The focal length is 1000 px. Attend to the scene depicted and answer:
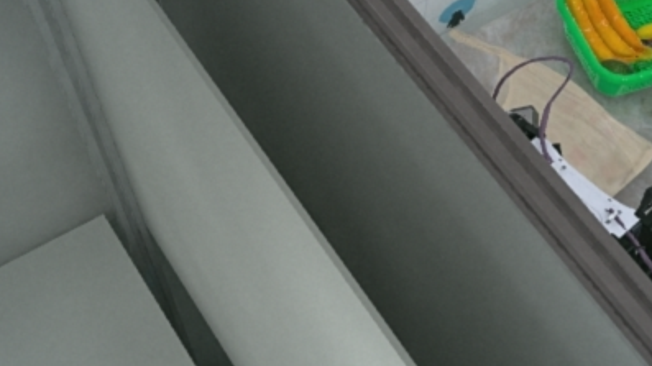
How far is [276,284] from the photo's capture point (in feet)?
3.183

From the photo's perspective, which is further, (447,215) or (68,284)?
(68,284)

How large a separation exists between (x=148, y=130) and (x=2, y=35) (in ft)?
1.044

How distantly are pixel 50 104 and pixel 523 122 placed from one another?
0.718 meters

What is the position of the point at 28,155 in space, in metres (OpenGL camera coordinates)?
(-0.467, 0.043, -1.622)

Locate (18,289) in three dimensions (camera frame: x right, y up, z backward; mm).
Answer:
(-520, -182, -1738)

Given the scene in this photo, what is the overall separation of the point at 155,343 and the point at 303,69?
0.783 metres

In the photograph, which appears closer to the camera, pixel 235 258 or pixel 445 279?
pixel 445 279

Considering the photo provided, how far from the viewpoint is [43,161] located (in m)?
1.653

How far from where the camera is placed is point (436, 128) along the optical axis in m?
0.803

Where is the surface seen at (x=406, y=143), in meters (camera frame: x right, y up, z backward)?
(0.071, 0.035, -0.880)

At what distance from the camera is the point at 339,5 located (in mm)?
866

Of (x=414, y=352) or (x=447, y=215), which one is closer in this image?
(x=447, y=215)

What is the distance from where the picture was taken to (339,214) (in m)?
1.199

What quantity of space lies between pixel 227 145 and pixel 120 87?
1.480ft

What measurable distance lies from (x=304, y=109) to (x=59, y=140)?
65.7cm

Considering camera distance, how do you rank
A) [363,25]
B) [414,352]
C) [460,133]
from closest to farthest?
[460,133] → [363,25] → [414,352]

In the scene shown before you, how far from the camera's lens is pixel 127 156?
1.583 m

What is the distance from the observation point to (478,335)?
0.955 meters

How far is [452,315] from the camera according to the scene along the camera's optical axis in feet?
3.275

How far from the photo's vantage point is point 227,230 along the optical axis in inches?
42.25

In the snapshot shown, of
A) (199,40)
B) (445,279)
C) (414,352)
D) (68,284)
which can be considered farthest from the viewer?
(68,284)

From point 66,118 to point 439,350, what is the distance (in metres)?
0.786
